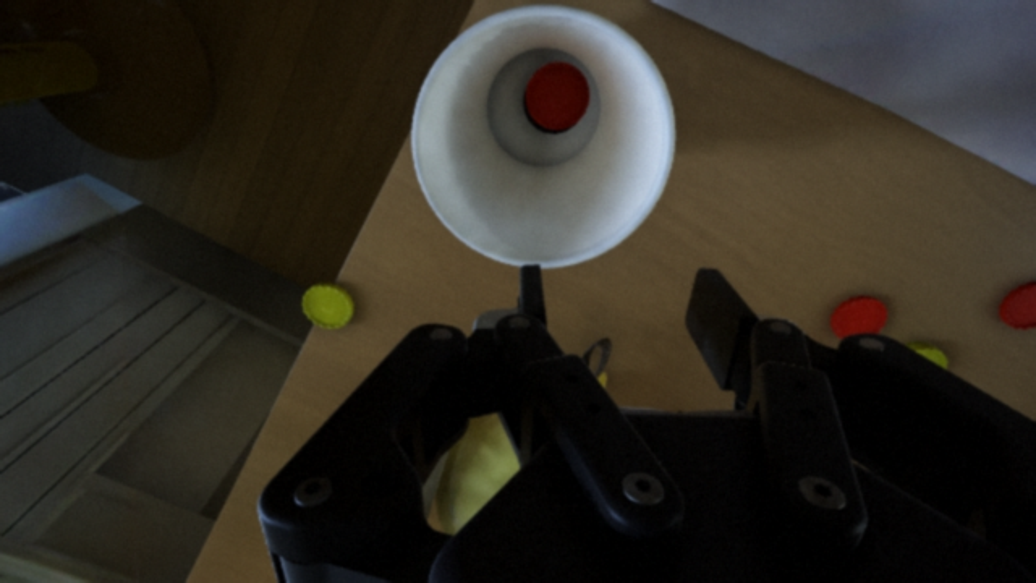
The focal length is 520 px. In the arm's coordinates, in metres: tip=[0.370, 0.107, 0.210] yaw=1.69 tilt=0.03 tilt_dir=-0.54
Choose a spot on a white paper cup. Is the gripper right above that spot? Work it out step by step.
White paper cup: pixel (565, 208)
Where the gripper would land: (582, 176)
Offset right in the picture ≈ -0.012 m
Offset up in the picture ≈ 0.003 m
Picture right, in the arm's axes = (cos(yaw), sin(yaw)) = (cos(1.69), sin(1.69)) = (-0.119, 0.993)
Picture up, in the arm's axes = (-sin(yaw), cos(yaw)) = (-0.993, -0.119)
Move = offset right × picture right + offset up × picture up = -0.012 × (-0.119, 0.993) + 0.003 × (-0.993, -0.119) = (-0.002, -0.012) m
Goal = tip + move = (0.370, 0.107) + (-0.002, -0.012) = (0.368, 0.095) m
Distance to move = √((-0.002)² + (-0.012)²) = 0.012 m
Lined up (within 0.02 m)? 0.012 < 0.02, so yes
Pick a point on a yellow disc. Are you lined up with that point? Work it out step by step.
Yellow disc: pixel (324, 300)
Where the gripper would land: (582, 176)
Offset right in the picture ≈ -0.161 m
Offset up in the picture ≈ -0.082 m
Picture right, in the arm's axes = (cos(yaw), sin(yaw)) = (cos(1.69), sin(1.69)) = (-0.119, 0.993)
Picture up, in the arm's axes = (-sin(yaw), cos(yaw)) = (-0.993, -0.119)
Move = offset right × picture right + offset up × picture up = -0.161 × (-0.119, 0.993) + (-0.082) × (-0.993, -0.119) = (0.101, -0.150) m
Goal = tip + move = (0.370, 0.107) + (0.101, -0.150) = (0.471, -0.043) m
Distance to move = √(0.101² + (-0.150)²) = 0.181 m
Lined up (within 0.02 m)? 0.181 ≥ 0.02, so no
